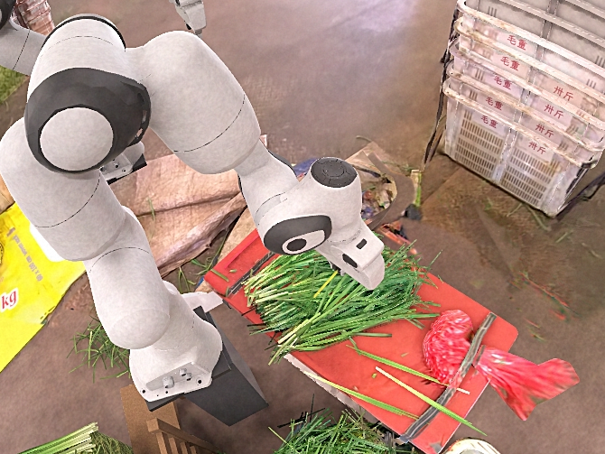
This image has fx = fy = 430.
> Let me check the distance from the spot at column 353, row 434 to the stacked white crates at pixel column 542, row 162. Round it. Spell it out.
one hundred thirteen centimetres
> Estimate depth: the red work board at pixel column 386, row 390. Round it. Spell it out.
eighty-seven centimetres
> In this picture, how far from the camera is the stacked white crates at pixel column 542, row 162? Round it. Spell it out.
one hundred thirty-eight centimetres
